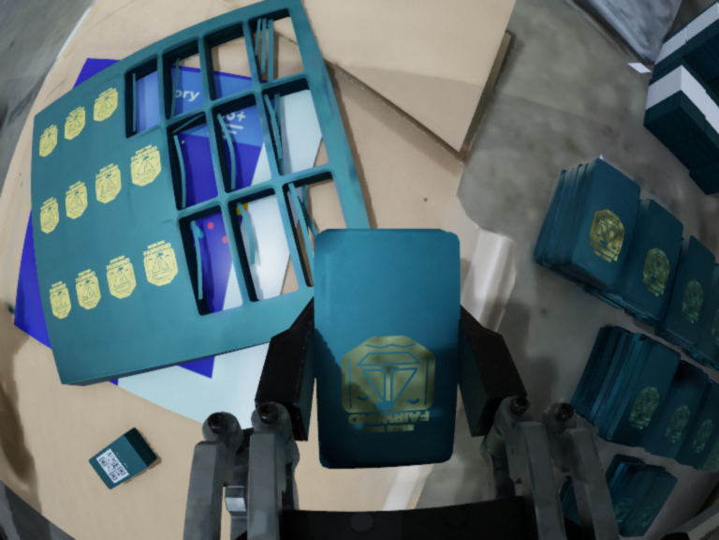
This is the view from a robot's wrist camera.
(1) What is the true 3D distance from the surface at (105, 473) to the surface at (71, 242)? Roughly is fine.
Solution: 25 centimetres.
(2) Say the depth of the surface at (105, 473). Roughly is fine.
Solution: 26 centimetres.
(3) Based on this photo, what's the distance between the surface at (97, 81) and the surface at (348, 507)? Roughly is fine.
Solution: 51 centimetres.
